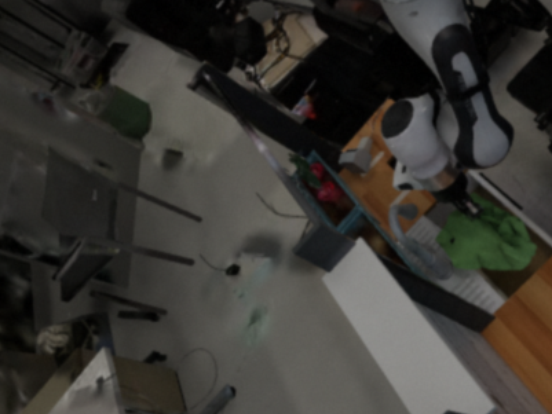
The green towel located at 515,246 is at a depth of 1.1 metres.
In this image, the depth of pixel 461,384 is roughly 0.6 metres.
The distance of pixel 377,231 from pixel 448,161 is about 0.3 metres.
The camera is separated from pixel 478,66 by 0.8 metres.
The camera is separated from the grey faucet located at 427,256 by 1.2 metres.
Looking through the camera, pixel 237,372 is about 2.5 metres away.
From pixel 478,66 to the grey faucet located at 427,256 it is 0.5 metres.
Looking at pixel 377,231 and pixel 448,161, the one further back is pixel 377,231.
